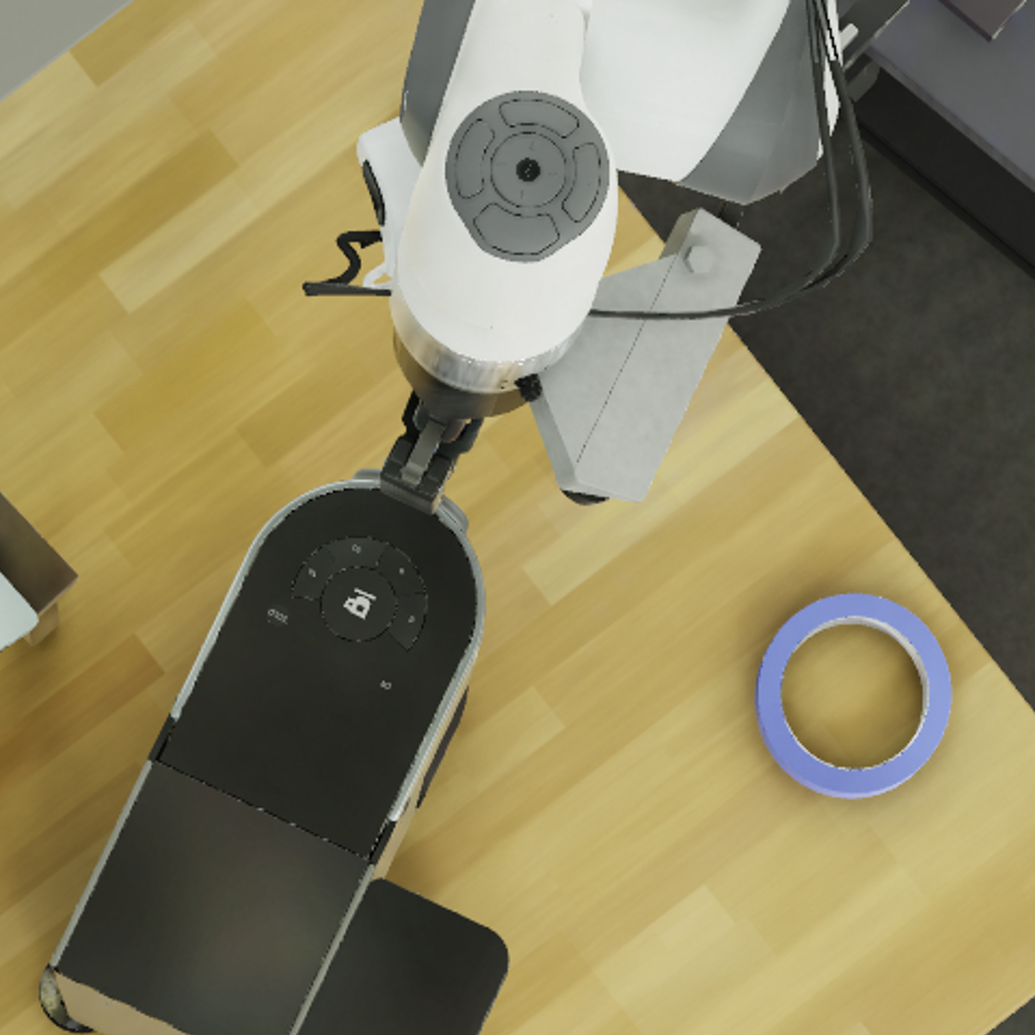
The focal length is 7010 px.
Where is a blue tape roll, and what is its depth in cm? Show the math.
Position in the image: (904, 621)
Edges: (852, 594), (852, 797)
Size in the image = 797 - 594 = 203 px
Real size ≈ 10.4 cm
Depth = focal length · real size / size in the image = 7010 · 10.4 / 203 = 359.1 cm
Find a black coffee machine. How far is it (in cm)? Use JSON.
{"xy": [327, 776], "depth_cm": 328.1}
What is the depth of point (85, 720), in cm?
358.7
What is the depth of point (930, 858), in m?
3.592
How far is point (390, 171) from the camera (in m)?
3.093
